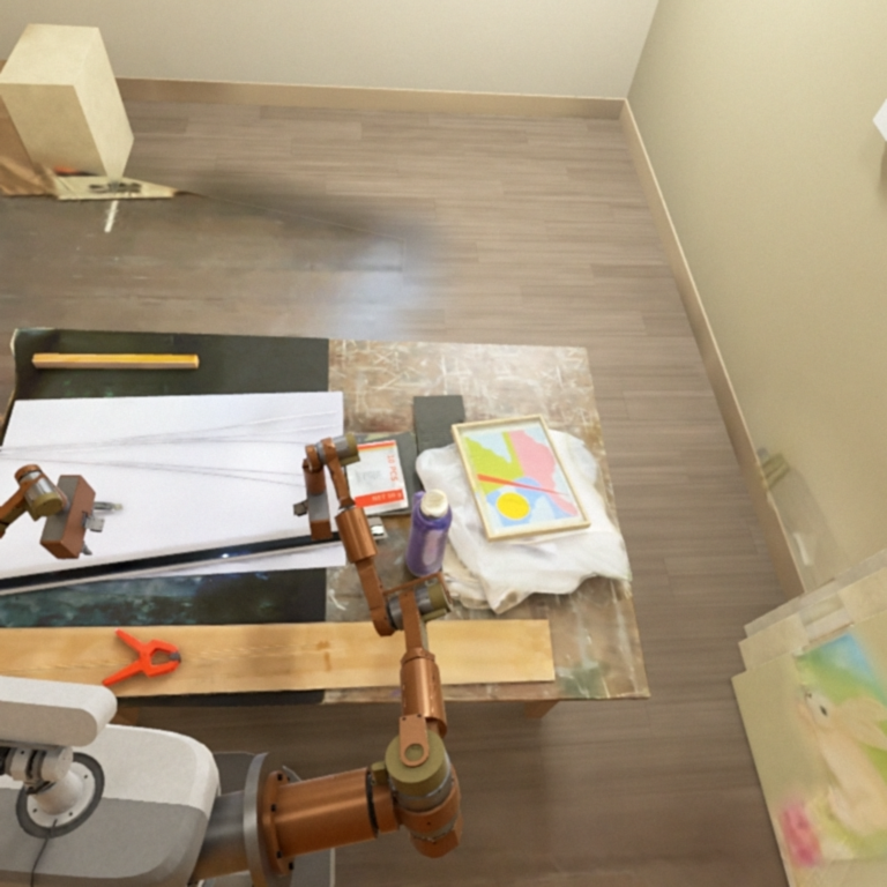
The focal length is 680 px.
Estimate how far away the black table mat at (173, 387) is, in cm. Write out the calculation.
Actual size ≈ 82.1 cm
Endpoints: (13, 387), (329, 387)
Apparent size = 329 − 13 = 316 px
Distance from the camera = focal length × actual size ÷ apparent size = 680 × 82.1 ÷ 316 = 176.7 cm
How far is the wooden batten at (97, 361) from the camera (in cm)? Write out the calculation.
Actual size ≈ 42.6 cm
Endpoints: (32, 361), (198, 361)
Apparent size = 198 − 32 = 166 px
Distance from the camera = focal length × actual size ÷ apparent size = 680 × 42.6 ÷ 166 = 174.5 cm
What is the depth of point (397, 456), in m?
1.762
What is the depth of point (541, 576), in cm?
157.1
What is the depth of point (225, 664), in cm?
146.6
